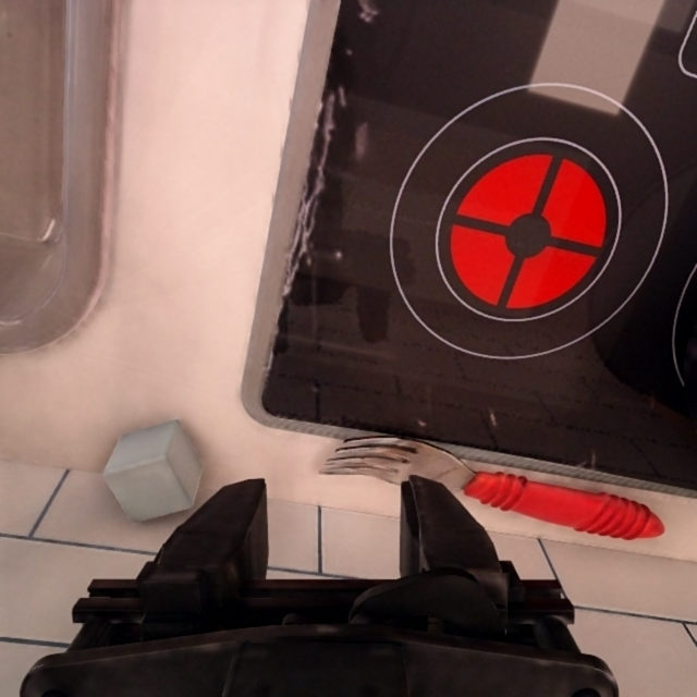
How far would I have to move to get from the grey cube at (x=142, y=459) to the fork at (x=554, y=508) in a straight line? Estimated: 16.0 centimeters.
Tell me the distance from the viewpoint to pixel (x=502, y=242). 19.5 centimeters, roughly.
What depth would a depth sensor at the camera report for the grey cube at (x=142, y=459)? Close to 20.5 centimeters.
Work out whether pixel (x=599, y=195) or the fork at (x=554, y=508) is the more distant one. The farther one is the fork at (x=554, y=508).
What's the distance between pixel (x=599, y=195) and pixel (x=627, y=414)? approx 8.9 centimeters
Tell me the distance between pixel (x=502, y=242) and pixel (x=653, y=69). I'd say 6.4 centimeters.
